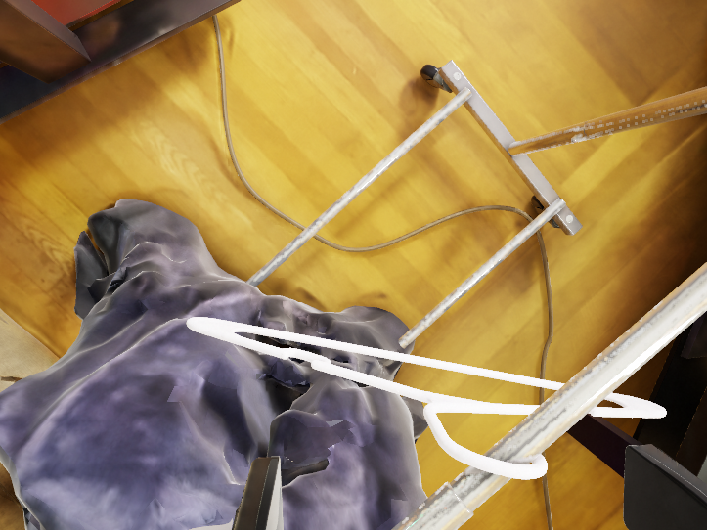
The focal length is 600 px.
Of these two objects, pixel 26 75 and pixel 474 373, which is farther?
pixel 26 75

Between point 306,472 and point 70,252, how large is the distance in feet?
2.42

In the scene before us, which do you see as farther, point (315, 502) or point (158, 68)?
point (158, 68)

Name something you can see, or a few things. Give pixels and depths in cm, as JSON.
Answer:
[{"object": "metal clothes rack", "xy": [465, 97], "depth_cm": 102.9}, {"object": "white hanger", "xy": [210, 326], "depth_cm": 49.7}]

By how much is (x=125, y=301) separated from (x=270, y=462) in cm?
63.8

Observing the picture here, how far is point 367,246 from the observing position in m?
1.15

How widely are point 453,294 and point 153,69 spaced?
678mm

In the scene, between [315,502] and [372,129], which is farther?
[372,129]

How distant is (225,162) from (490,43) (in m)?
0.55

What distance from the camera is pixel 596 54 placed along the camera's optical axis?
1.16 metres

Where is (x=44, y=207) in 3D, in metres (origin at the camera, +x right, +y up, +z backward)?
(-0.566, 0.105, -1.103)

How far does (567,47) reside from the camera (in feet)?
3.77

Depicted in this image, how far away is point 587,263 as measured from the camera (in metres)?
1.19

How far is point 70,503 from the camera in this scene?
411mm

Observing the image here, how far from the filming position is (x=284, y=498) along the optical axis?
49.1 centimetres

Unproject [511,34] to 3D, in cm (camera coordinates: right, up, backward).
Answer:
(29.9, 43.5, -114.0)

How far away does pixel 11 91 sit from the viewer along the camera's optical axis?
3.310ft

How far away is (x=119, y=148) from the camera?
1104 millimetres
